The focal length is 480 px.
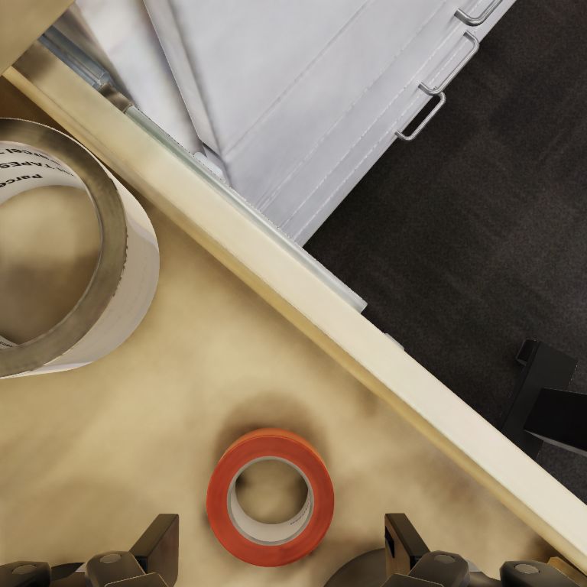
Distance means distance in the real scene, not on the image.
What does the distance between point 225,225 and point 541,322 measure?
0.97m

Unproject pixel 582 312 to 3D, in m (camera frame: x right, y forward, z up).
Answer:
(0.579, 0.964, -0.039)

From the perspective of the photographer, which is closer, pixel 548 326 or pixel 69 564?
pixel 69 564

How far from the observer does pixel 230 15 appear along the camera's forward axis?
0.17 metres

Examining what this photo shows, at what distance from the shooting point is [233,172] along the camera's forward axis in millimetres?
293

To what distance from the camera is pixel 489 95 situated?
101.3cm

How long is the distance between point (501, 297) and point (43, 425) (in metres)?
0.92

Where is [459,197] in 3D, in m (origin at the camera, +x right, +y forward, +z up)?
(0.341, 0.986, 0.197)

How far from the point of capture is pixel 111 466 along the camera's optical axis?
21.6 centimetres

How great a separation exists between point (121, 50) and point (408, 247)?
2.797ft

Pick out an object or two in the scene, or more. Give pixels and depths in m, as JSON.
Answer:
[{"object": "small red tape roll", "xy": [306, 460], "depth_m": 0.199}]

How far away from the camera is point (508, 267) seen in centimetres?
97.2

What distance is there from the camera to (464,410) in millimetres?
143

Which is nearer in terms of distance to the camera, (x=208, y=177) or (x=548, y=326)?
(x=208, y=177)

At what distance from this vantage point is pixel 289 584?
0.697 feet

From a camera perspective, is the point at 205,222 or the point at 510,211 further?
the point at 510,211

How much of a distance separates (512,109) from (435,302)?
44.4cm

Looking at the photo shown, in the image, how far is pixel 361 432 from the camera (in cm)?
22.0
